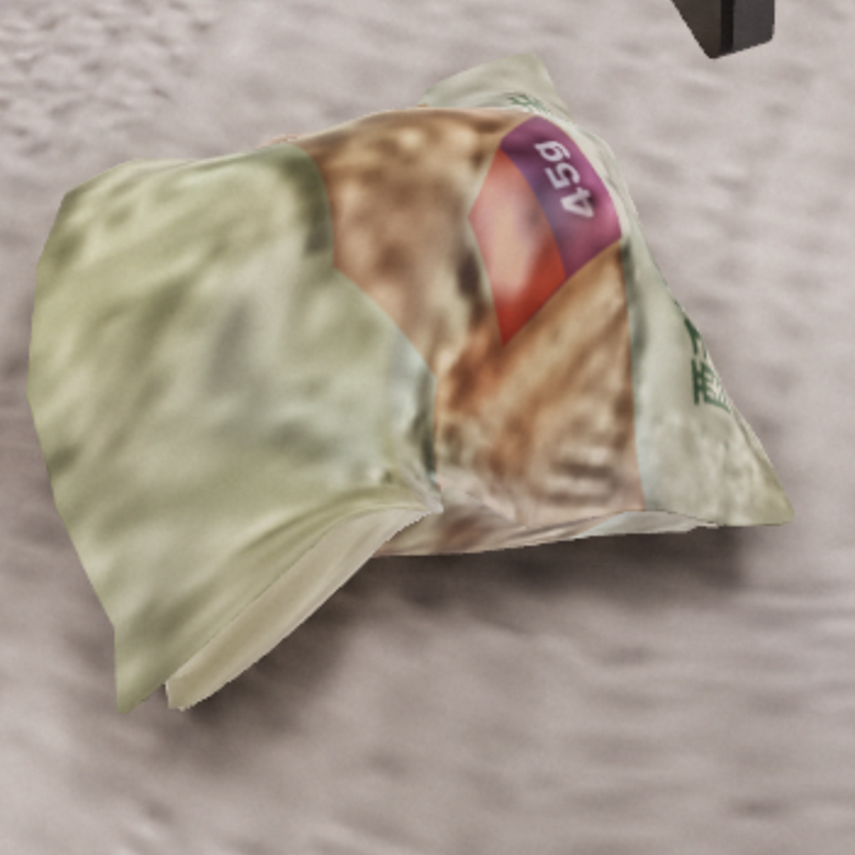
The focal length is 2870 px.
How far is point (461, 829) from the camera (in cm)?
32.3
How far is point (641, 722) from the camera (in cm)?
33.3
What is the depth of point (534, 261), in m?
0.339
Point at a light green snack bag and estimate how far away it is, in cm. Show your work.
Pixel: (291, 446)
Opposite edges: (46, 469), (664, 278)
Apparent size = sqrt((664 - 46)^2 + (469 - 278)^2) = 647 px
Real size ≈ 7.7 cm
Depth = focal length * real size / apparent size = 2870 * 7.7 / 647 = 34.2 cm
